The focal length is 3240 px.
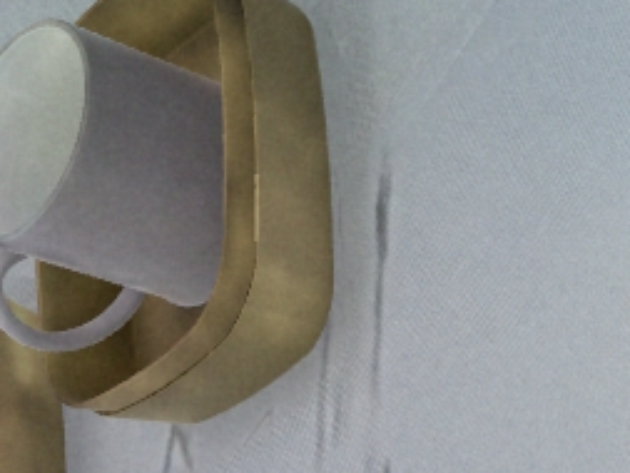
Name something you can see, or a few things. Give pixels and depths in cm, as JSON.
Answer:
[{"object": "gold container", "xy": [292, 185], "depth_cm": 118.6}, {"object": "white mug", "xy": [105, 123], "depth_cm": 115.7}]

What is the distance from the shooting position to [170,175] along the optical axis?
1174 mm

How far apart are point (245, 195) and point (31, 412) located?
17.5 cm

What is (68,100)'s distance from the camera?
123.3 cm

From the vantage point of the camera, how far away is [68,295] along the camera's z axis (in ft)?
4.097

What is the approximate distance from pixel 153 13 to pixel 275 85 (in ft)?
0.293

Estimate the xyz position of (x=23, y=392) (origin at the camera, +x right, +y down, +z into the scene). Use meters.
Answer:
(-0.116, 0.062, 1.295)

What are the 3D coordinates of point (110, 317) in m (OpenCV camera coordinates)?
(-0.076, 0.030, 1.220)

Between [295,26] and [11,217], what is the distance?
129mm

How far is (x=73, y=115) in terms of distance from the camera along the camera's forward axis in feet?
4.062

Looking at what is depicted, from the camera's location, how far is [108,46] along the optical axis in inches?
46.43

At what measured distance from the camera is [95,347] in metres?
1.242

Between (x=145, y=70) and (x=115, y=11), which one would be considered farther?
(x=115, y=11)

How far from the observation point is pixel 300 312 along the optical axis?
117.4 centimetres

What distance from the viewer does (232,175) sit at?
3.821 feet

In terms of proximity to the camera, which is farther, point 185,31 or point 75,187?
point 185,31

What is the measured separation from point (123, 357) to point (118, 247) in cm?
7.7
